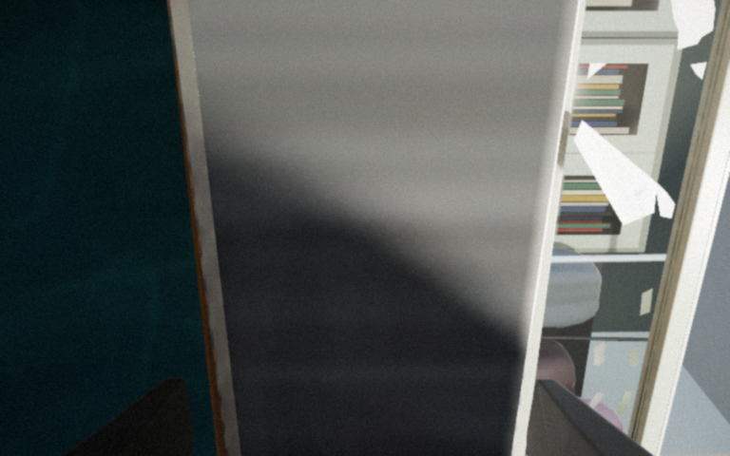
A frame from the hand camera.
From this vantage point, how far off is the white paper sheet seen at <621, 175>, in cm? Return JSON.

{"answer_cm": 77.4}

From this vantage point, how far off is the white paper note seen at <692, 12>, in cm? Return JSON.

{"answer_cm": 73.5}

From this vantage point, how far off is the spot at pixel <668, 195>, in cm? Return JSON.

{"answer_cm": 82.7}

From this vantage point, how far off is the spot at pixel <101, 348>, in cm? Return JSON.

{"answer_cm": 87.7}

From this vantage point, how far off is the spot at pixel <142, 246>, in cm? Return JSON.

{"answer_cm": 81.5}

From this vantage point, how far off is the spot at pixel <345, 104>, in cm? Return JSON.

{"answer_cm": 3.9}

